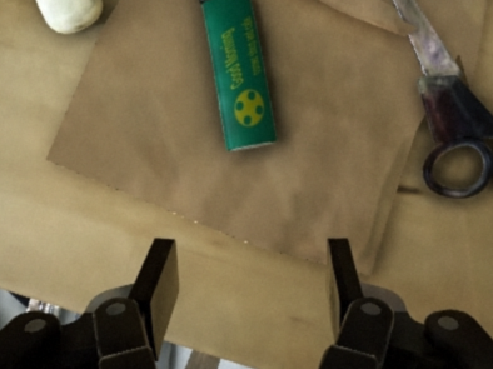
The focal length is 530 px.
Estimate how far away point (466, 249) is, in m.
0.260
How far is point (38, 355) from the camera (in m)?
0.127
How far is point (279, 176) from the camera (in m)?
0.259
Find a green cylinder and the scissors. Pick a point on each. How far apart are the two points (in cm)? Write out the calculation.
Green cylinder: pixel (227, 41), depth: about 25.0 cm
Scissors: pixel (452, 115), depth: about 25.8 cm
Gap in the image plane: about 11.5 cm
Depth gap = 25.8 - 25.0 = 0.8 cm
Straight-line distance = sqrt(gap in the image plane^2 + depth gap^2) = sqrt(11.5^2 + 0.8^2) = 11.5 cm
